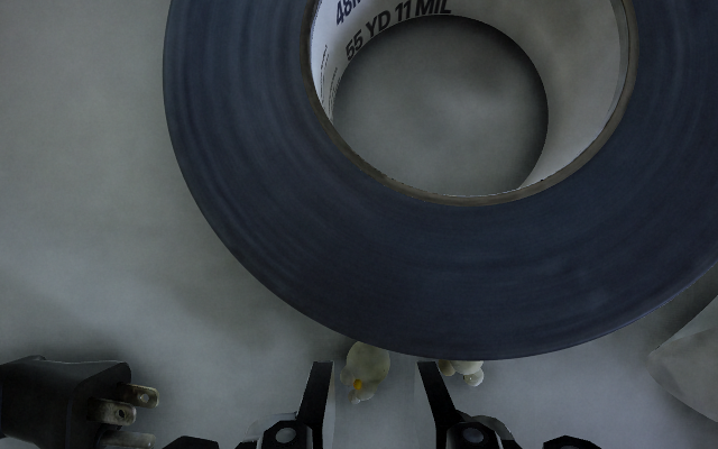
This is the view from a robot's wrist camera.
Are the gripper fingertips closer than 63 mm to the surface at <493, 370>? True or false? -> True
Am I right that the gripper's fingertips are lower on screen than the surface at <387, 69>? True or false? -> True.
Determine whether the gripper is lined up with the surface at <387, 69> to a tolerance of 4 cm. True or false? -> False
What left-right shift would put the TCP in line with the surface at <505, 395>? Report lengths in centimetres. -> 4.8 cm right to line up with the surface at <505, 395>.
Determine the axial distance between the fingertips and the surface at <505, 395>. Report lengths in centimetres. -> That'd be 1.2 cm.
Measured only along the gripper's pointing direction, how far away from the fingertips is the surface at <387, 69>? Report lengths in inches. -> Roughly 1.4 in ahead of the tips.
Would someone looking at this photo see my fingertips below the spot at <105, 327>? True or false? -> True.
